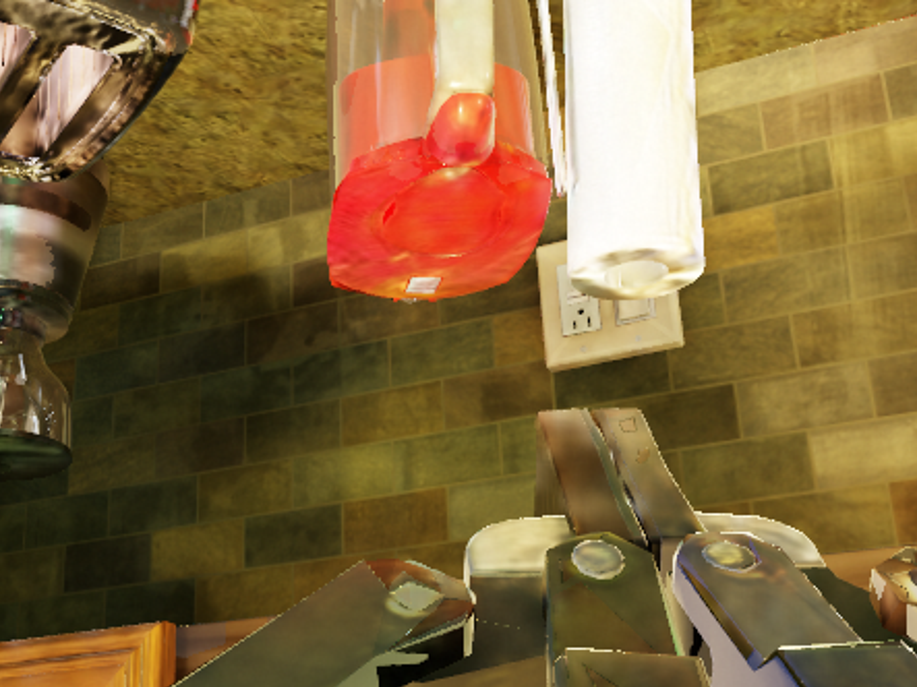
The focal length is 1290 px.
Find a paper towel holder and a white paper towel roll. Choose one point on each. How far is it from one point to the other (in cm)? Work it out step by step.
Paper towel holder: pixel (543, 3), depth ~ 87.9 cm
White paper towel roll: pixel (653, 81), depth ~ 83.6 cm
Gap in the image plane ~ 9.2 cm
Depth gap = 87.9 - 83.6 = 4.3 cm
Distance = sqrt(gap in the image plane**2 + depth gap**2) = sqrt(9.2**2 + 4.3**2) = 10.2 cm
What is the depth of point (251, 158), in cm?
123.5
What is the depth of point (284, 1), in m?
1.012
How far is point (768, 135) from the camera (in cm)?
108.0
